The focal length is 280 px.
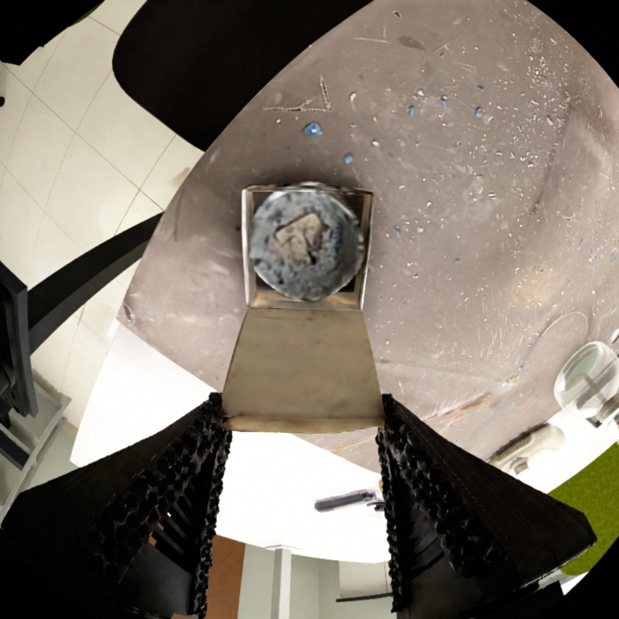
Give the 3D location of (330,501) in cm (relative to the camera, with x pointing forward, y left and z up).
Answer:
(27.5, -2.4, -22.0)

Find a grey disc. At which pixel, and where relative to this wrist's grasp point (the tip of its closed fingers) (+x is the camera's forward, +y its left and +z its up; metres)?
(286, 237), offset (0.030, 0.009, 0.069)

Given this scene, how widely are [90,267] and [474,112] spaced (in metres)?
0.416

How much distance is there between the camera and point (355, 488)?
0.265 meters

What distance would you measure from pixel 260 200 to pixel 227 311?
0.063m

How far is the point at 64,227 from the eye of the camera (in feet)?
2.813

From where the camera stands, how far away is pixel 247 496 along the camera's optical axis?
28.2 centimetres

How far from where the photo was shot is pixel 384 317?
15.2 cm

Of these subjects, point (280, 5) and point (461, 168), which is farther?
point (280, 5)

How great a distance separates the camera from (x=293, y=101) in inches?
3.89

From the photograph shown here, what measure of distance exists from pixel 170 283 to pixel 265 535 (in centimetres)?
47.4

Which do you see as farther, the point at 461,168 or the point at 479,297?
the point at 479,297

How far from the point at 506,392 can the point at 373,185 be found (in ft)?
0.643

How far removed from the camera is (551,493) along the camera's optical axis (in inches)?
27.62

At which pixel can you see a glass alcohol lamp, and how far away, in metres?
(584, 388), 0.147 metres

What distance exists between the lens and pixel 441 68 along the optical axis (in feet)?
0.283

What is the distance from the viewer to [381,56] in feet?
0.283

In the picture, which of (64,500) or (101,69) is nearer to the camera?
(64,500)

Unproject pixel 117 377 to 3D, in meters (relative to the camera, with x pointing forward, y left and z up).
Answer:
(0.186, 0.152, -0.054)
